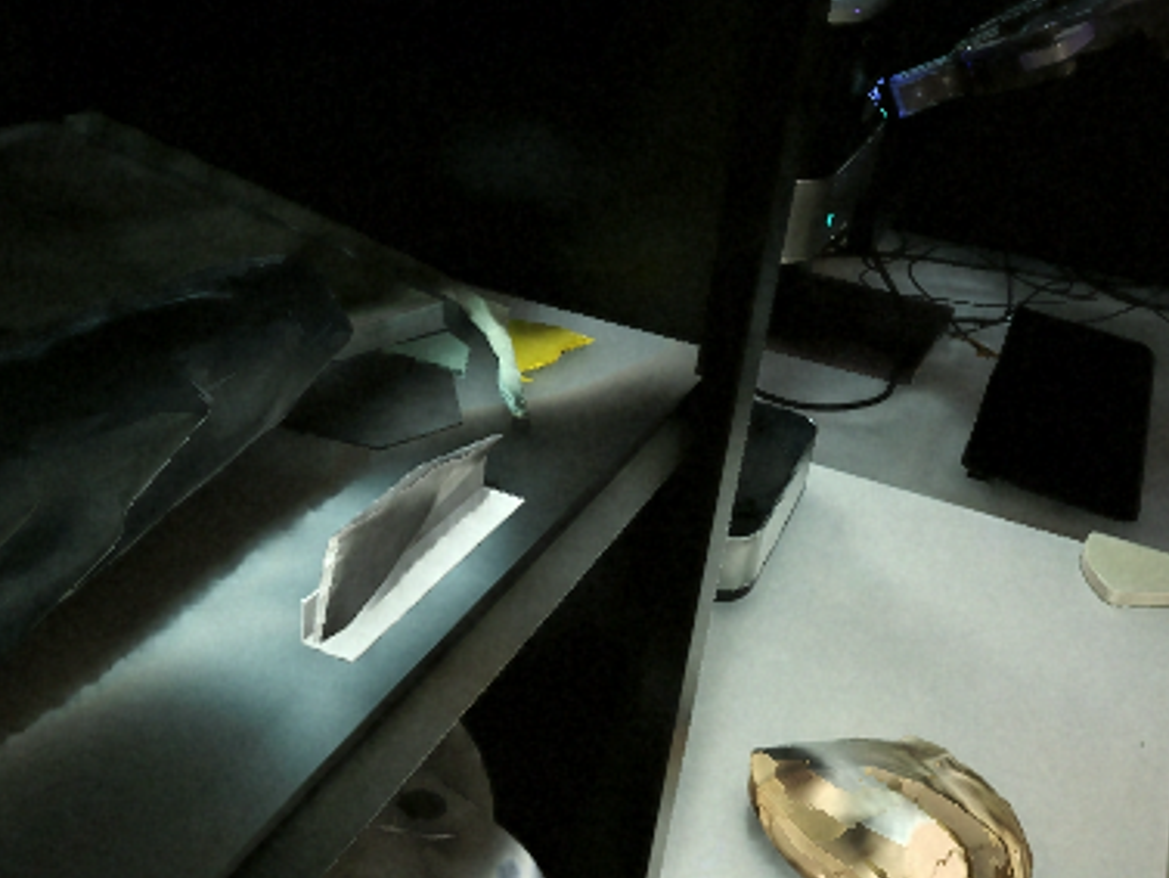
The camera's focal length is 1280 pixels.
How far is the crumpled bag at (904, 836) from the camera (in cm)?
59.5
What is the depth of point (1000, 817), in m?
0.593
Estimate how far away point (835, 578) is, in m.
0.838
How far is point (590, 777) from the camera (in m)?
0.533
